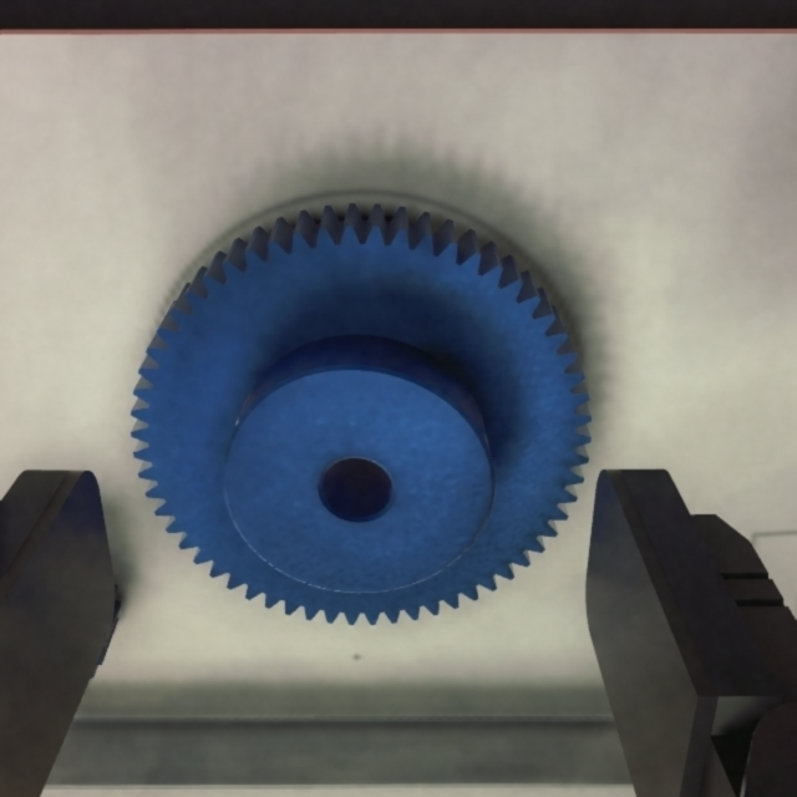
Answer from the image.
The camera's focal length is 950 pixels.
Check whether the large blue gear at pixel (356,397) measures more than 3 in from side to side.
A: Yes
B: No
B
